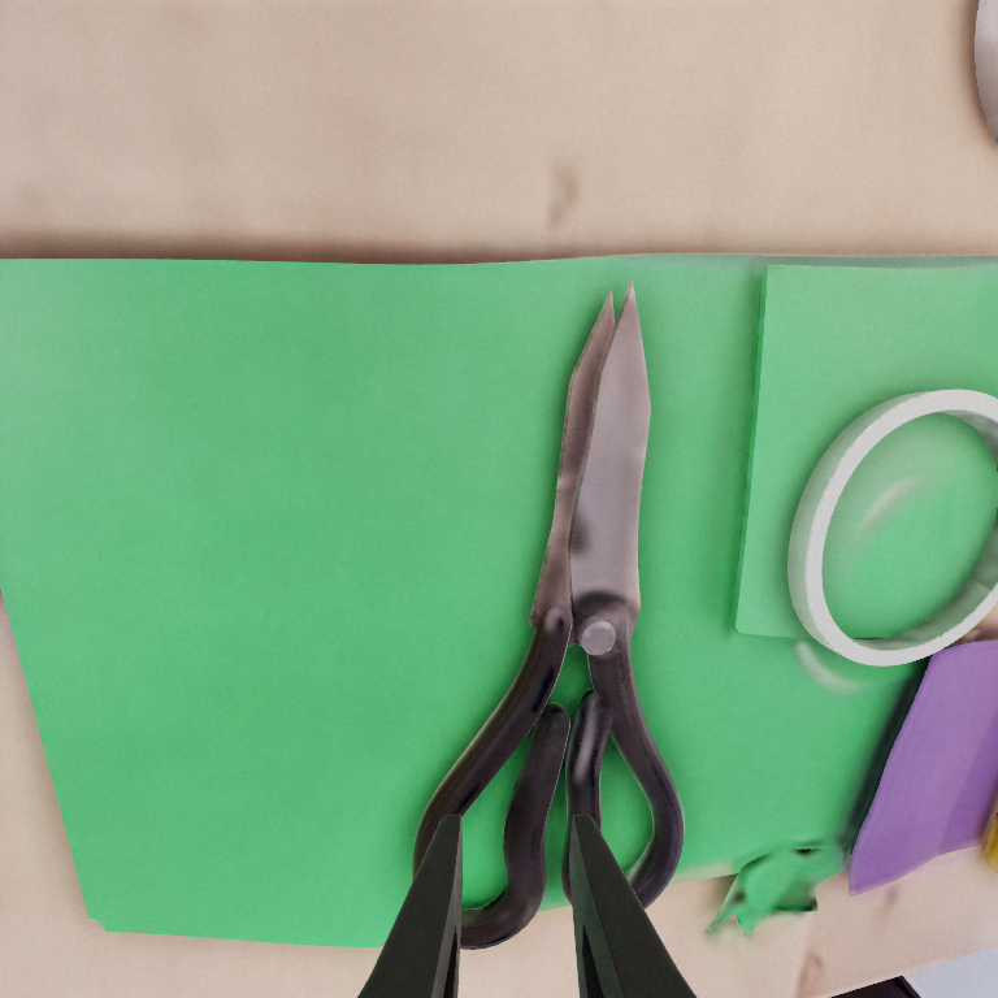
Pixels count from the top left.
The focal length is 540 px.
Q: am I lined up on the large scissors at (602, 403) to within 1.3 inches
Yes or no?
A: no
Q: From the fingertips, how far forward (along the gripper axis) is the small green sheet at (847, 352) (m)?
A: approx. 0.086 meters
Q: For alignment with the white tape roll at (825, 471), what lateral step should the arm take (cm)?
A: right 8.8 centimeters
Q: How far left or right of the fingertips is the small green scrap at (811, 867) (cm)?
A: right 11.6 centimeters
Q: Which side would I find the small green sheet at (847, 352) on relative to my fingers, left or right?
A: right
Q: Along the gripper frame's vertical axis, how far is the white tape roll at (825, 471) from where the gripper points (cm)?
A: up 4.4 centimeters
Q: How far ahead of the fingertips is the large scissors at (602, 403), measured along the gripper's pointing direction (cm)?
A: approx. 6.3 centimeters
